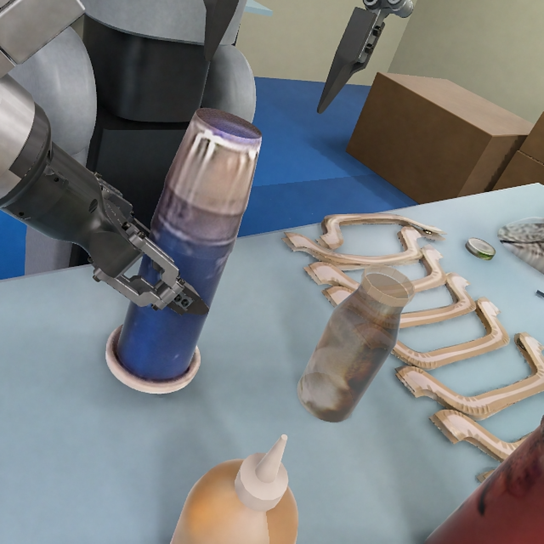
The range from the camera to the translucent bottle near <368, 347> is 41.6 cm.
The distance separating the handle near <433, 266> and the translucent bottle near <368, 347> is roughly 40.3 cm.
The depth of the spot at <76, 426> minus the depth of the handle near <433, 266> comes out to -37.1 cm.
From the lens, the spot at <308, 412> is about 48.1 cm away.
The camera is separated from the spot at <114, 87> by 52.5 cm.
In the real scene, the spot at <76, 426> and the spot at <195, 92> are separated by 38.6 cm, point to point.
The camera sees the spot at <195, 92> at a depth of 56.7 cm.
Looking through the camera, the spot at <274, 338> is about 55.0 cm away.
